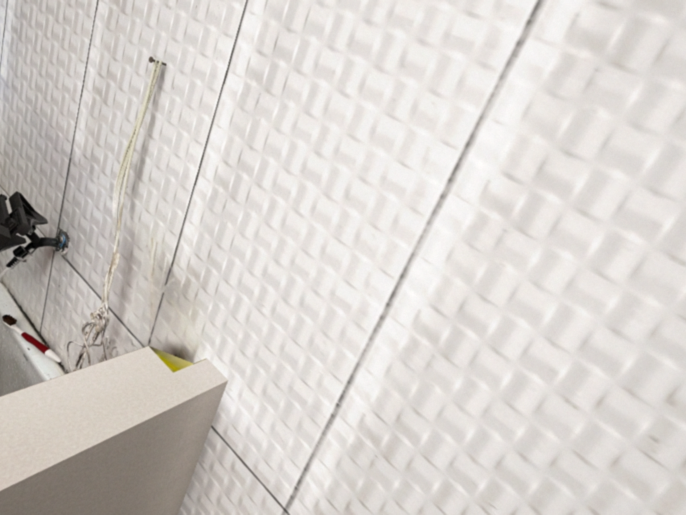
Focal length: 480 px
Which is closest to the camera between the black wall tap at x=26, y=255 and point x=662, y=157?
point x=662, y=157
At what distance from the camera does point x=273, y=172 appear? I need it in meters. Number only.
0.604
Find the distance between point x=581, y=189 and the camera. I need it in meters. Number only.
0.402
